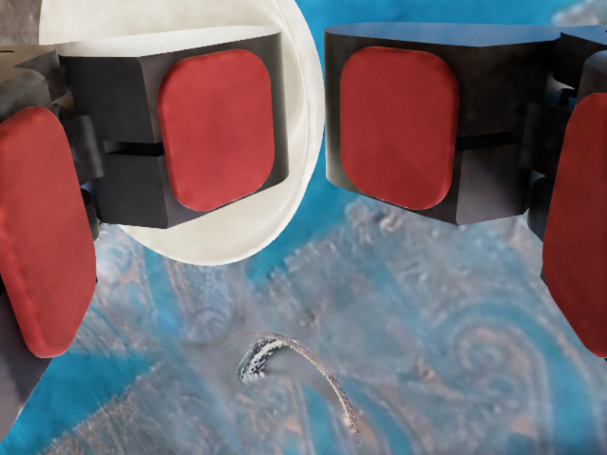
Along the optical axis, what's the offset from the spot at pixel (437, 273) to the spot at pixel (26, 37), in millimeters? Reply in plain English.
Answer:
The depth of the spot at pixel (26, 37) minus the depth of the spot at pixel (437, 273) comes out to 797 millimetres.
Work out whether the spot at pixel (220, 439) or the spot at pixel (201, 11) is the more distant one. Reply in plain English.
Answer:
Of the spot at pixel (220, 439) and the spot at pixel (201, 11), the one with the larger depth is the spot at pixel (220, 439).
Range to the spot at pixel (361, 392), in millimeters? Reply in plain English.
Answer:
The camera depth at the spot at pixel (361, 392) is 283 millimetres.
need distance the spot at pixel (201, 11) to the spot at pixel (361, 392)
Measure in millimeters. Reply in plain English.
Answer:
The segment joining the spot at pixel (201, 11) and the spot at pixel (361, 392) has a length of 205 millimetres.
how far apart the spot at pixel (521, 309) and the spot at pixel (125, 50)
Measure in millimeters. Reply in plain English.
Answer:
The spot at pixel (521, 309) and the spot at pixel (125, 50) sit about 191 millimetres from each other.
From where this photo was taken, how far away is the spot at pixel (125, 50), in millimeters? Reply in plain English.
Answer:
The photo places the spot at pixel (125, 50) at a depth of 109 millimetres.
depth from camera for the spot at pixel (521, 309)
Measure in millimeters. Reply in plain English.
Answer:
The spot at pixel (521, 309) is at a depth of 227 millimetres.
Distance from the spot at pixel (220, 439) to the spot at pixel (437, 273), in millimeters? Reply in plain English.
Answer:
The direct distance between the spot at pixel (437, 273) and the spot at pixel (220, 439) works out to 203 millimetres.
